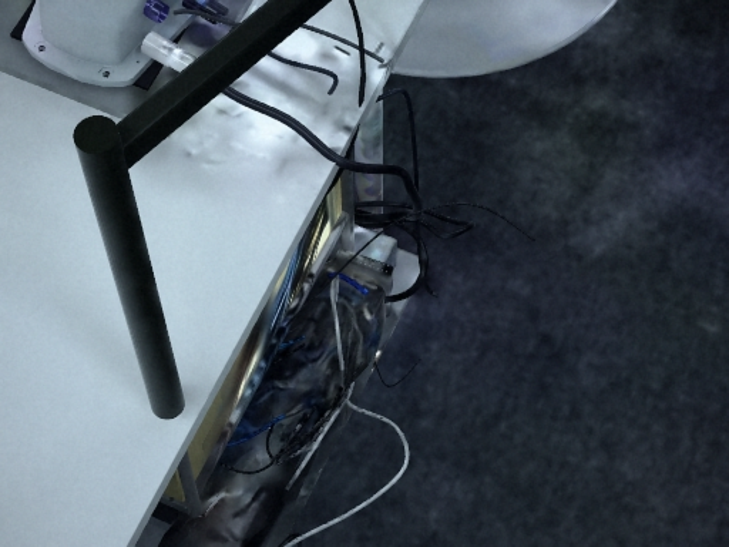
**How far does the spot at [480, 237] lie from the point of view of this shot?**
2.73 meters

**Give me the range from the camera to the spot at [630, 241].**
2.73 meters

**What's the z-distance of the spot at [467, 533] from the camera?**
2.51 meters

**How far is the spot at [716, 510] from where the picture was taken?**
2.53 meters

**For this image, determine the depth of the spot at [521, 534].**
2.51 meters

